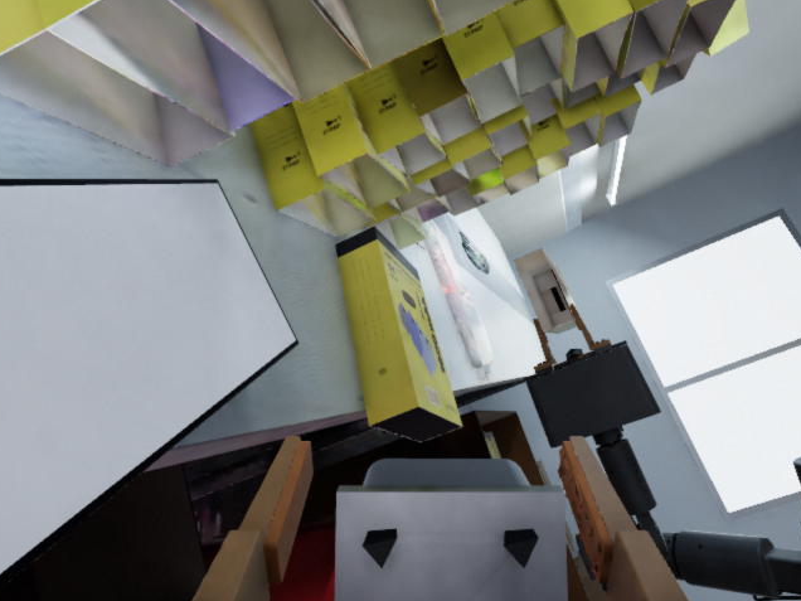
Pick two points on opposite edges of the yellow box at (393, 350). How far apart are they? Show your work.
True size ≈ 20.6 cm
Edges: (359, 231), (420, 442)
Size in pixels = sqrt((420 - 359)^2 + (442 - 231)^2) = 220 px
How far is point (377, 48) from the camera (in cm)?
27.3
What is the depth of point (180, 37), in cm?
27.7
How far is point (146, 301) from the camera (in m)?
0.181
